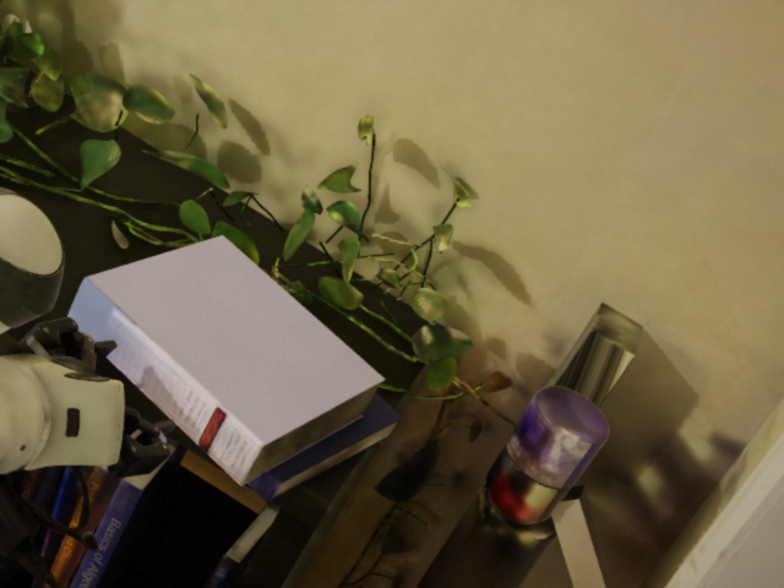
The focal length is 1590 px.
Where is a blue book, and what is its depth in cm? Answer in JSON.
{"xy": [384, 420], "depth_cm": 156.0}
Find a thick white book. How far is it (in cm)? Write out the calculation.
Pixel: (263, 386)
Endpoints: (134, 262), (321, 440)
Apparent size = sqrt((321 - 134)**2 + (440 - 262)**2) = 258 px
True size ~ 24.3 cm
Distance = focal length * true size / apparent size = 1590 * 24.3 / 258 = 149.8 cm
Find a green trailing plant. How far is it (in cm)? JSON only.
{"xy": [430, 339], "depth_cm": 171.5}
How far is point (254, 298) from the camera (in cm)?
153.4
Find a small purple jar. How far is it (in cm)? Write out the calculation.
Pixel: (534, 442)
Endpoints: (530, 477), (584, 396)
Apparent size = sqrt((584 - 530)**2 + (477 - 396)**2) = 97 px
True size ~ 10.3 cm
Distance = focal length * true size / apparent size = 1590 * 10.3 / 97 = 168.8 cm
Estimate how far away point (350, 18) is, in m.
1.72
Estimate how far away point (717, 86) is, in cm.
162.2
